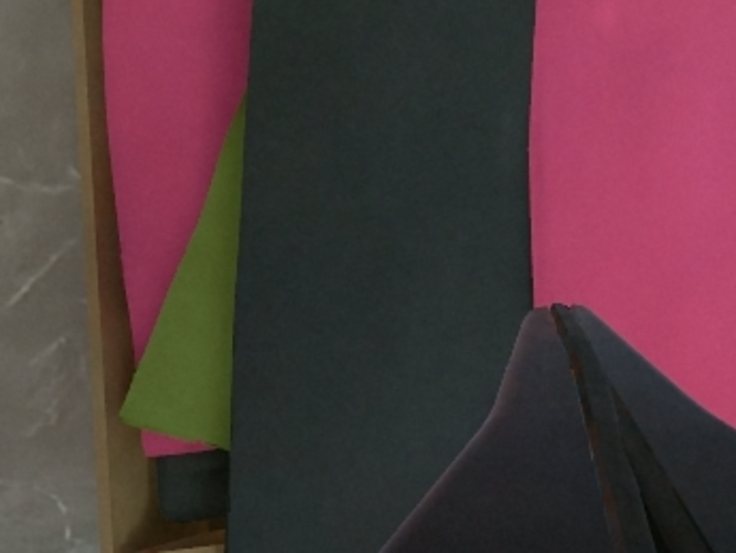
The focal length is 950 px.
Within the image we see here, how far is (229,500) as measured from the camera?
0.209 meters

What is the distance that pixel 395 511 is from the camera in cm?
19.5

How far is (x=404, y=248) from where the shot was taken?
20.1 centimetres

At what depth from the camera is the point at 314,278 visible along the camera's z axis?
0.205 meters

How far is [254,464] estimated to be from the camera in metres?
0.205

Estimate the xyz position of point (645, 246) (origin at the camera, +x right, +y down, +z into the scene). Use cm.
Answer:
(5.5, -0.6, 18.2)

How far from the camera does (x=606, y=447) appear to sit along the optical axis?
63mm

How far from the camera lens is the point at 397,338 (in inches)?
7.81

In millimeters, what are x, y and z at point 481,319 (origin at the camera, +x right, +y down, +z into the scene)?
(24, 9, 194)

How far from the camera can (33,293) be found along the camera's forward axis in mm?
297

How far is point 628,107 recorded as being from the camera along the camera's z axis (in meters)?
0.187

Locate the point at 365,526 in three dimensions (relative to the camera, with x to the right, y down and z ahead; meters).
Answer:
(0.001, 0.051, 0.197)
